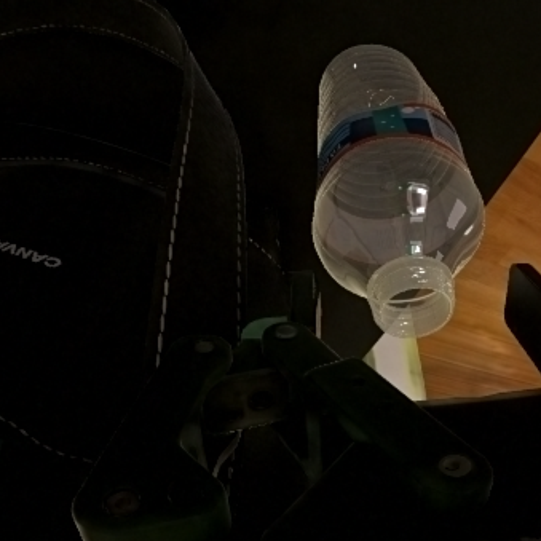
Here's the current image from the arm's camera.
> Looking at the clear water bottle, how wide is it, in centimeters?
6.3
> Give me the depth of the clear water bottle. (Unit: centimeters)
17.3
